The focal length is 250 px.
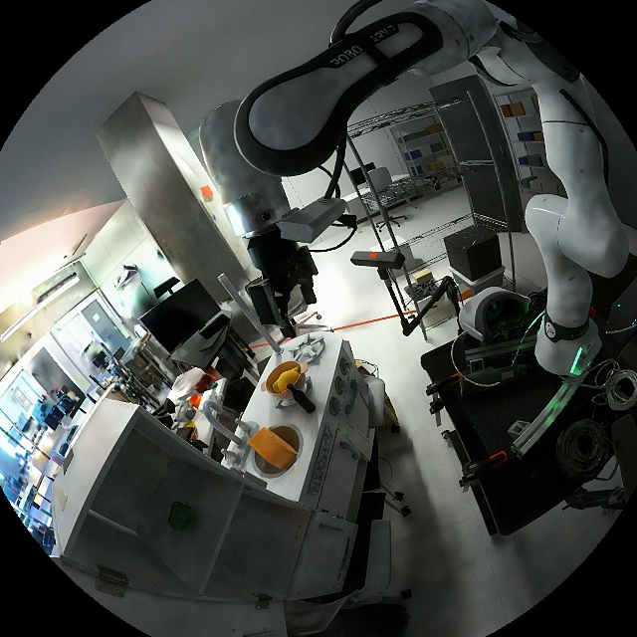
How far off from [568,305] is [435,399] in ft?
1.48

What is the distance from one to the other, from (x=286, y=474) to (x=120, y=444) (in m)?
0.39

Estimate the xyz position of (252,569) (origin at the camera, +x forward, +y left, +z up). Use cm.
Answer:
(36.8, 16.3, -61.7)

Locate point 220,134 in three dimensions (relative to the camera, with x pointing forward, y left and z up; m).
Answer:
(0.220, 0.116, 0.217)

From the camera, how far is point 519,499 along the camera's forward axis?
0.29 metres

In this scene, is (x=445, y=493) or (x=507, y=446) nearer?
(x=507, y=446)

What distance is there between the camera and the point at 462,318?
1.987 feet

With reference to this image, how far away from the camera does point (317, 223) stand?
0.832ft

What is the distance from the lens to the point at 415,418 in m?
1.33

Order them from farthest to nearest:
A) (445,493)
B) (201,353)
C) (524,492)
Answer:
1. (201,353)
2. (445,493)
3. (524,492)

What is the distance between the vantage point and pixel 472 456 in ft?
1.43

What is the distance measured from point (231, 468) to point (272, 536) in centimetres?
25.3

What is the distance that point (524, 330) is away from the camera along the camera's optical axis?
0.60 meters

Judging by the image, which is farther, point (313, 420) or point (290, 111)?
point (313, 420)

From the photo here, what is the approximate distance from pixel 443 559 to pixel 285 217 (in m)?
1.38

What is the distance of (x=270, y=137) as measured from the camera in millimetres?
159

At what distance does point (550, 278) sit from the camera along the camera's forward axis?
33.6 cm
